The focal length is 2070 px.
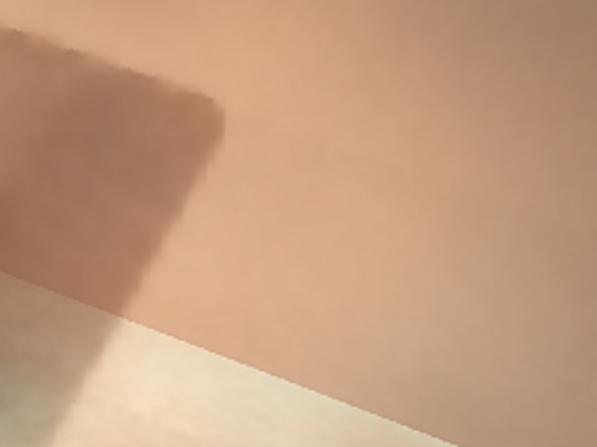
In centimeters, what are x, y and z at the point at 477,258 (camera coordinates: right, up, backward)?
(28.4, -5.7, -333.8)

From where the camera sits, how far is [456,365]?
10.540 feet

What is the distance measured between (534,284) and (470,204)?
18.1 centimetres

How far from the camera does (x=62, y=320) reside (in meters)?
3.209

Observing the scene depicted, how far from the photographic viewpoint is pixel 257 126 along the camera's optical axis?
3472mm

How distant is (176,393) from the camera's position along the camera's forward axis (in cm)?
314.4

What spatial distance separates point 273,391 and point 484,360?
0.332m

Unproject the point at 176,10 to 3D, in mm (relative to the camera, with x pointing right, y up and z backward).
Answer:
(-213, 373, -3617)

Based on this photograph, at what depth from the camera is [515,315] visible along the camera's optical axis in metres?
3.277

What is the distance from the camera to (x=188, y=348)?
3.194 meters

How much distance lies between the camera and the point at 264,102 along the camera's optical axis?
11.495 feet

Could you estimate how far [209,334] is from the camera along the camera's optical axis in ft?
10.543

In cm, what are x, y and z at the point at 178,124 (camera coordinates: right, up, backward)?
(-20.0, 16.7, -346.3)

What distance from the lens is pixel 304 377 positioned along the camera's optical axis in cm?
317.9
